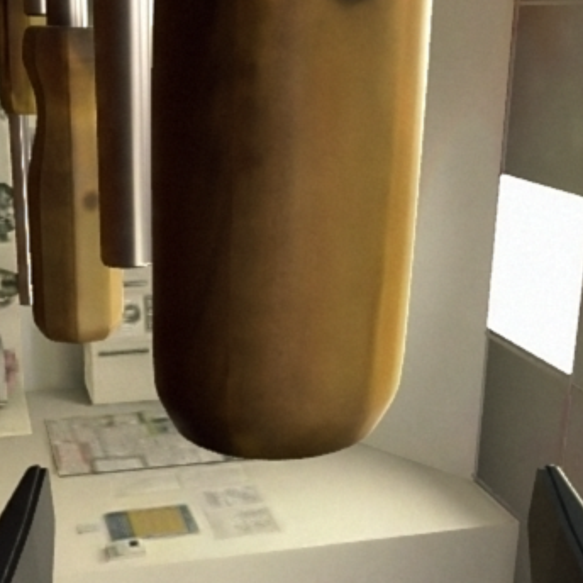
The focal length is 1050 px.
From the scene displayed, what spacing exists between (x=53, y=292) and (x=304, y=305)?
1.021 ft

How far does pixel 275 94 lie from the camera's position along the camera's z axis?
0.397 ft

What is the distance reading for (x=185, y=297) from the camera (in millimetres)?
132

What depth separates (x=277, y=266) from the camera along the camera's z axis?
0.412 ft

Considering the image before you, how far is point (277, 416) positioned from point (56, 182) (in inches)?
11.83

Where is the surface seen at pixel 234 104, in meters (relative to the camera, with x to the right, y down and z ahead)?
(-0.007, -0.021, 0.122)

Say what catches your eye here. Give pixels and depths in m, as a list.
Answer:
- foosball stick (329, 256): 0.126 m

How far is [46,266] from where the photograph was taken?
42.1 centimetres

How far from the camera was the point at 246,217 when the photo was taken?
0.12m

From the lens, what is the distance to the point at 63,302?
1.387ft

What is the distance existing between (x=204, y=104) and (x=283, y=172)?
12mm

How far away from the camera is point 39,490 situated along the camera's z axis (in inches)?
5.84

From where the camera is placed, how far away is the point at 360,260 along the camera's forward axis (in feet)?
0.42

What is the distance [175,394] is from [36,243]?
0.30 meters

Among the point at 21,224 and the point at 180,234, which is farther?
the point at 21,224

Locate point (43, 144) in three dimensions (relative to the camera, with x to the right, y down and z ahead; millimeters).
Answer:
(-97, -57, 412)

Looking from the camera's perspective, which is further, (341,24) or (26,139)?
(26,139)

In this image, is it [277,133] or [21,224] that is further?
[21,224]
